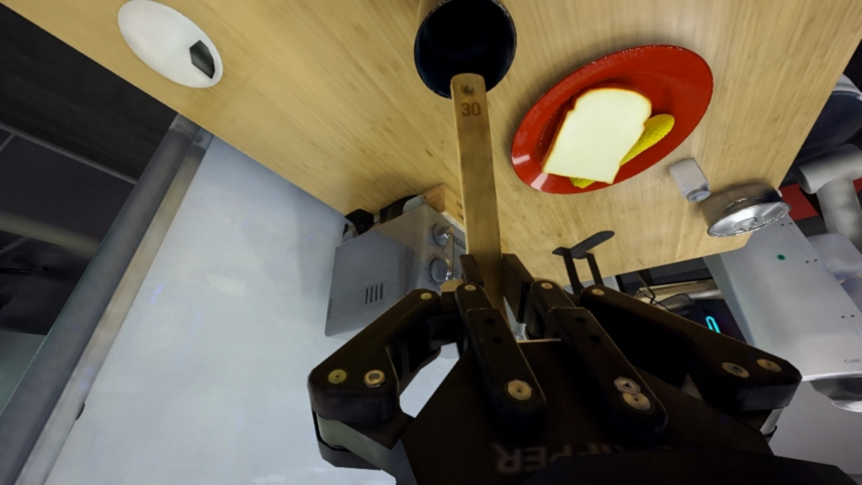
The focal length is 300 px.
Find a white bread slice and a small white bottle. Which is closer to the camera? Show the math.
White bread slice: at (583, 153), depth ≈ 43.8 cm
Small white bottle: at (694, 192), depth ≈ 49.6 cm
Depths: 43.8 < 49.6
Answer: white bread slice
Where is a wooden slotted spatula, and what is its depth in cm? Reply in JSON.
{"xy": [477, 128], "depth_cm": 20.2}
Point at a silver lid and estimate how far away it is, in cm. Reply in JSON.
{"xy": [725, 226], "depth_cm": 60.9}
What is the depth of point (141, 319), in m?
0.378
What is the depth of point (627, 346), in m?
0.118
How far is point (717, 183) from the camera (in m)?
0.578
